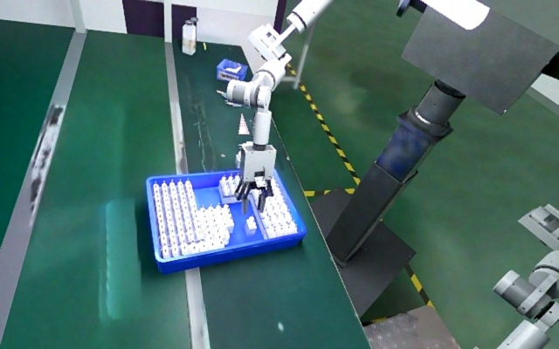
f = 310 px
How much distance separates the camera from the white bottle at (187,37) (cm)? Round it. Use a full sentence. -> The depth of the white bottle at (187,37) is 171 cm.
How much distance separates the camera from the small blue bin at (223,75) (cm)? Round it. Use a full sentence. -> The depth of the small blue bin at (223,75) is 165 cm.
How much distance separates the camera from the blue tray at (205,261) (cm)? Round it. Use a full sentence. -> The depth of the blue tray at (205,261) is 89 cm.
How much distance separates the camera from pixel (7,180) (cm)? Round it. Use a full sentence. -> The depth of pixel (7,180) is 96 cm.
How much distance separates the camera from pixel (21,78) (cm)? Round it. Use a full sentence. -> The depth of pixel (21,78) is 130 cm.
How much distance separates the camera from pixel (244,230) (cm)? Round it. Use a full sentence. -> The depth of pixel (244,230) is 101 cm.
